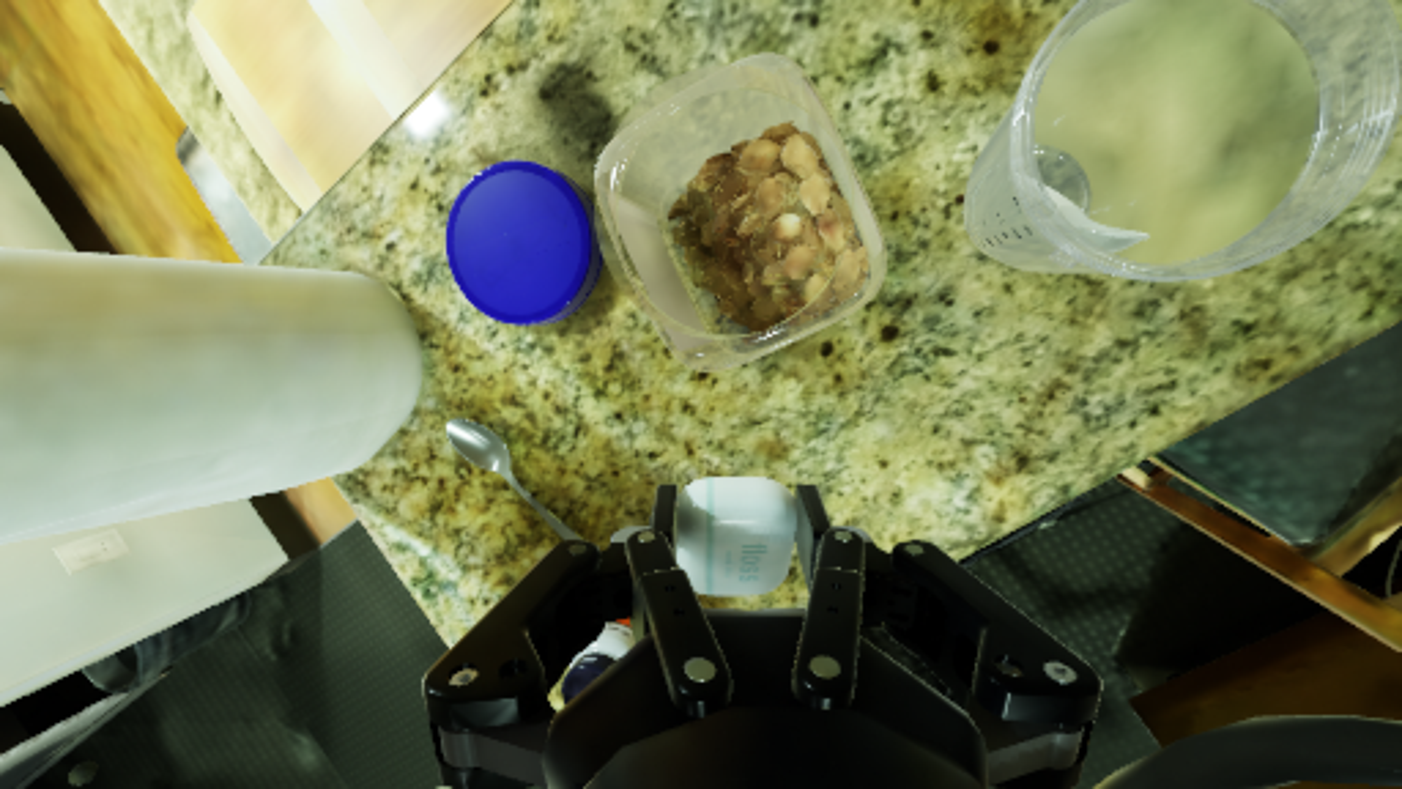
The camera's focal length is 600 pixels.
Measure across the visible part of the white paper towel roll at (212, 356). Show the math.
Real span ≈ 14.7 cm
Edge pixels: (212, 263), (212, 503)
Span in pixels = 503 - 263 = 240 px
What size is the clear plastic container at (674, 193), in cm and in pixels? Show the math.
Real span ≈ 12.2 cm
Edge pixels: (668, 79), (790, 344)
Span in pixels = √((790 - 668)² + (344 - 79)²) = 292 px
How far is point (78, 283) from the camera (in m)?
0.274
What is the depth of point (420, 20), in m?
0.529
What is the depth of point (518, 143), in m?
0.432
